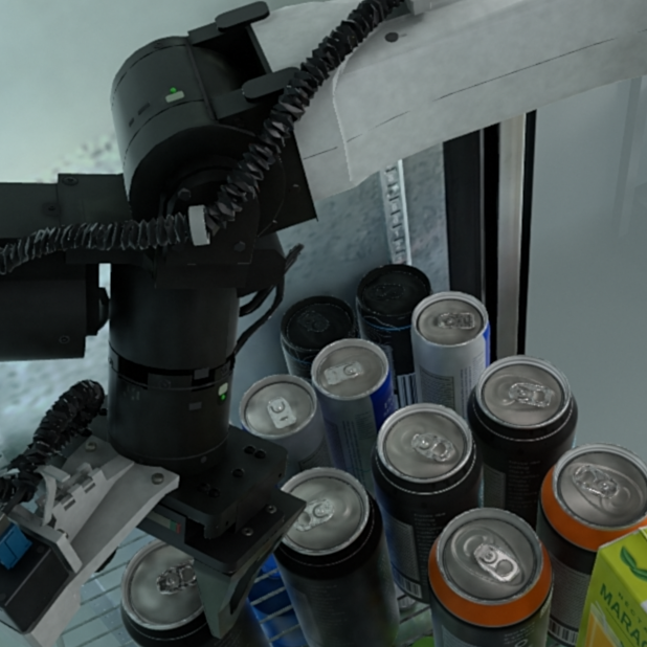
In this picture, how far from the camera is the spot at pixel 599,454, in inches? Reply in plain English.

The range from the camera to the spot at pixel 599,454 is 18.9 in.

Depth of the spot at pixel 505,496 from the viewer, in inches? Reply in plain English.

From the lens, the spot at pixel 505,496 is about 21.3 in away.

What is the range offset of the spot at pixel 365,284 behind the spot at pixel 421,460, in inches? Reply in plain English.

The extra depth of the spot at pixel 365,284 over the spot at pixel 421,460 is 5.9 in.

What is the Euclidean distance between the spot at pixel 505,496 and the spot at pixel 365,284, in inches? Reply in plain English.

As the crow flies, the spot at pixel 505,496 to the spot at pixel 365,284 is 7.4 in.

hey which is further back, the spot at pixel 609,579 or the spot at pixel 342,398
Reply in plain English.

Depth comparison of the spot at pixel 609,579 and the spot at pixel 342,398: the farther is the spot at pixel 342,398.

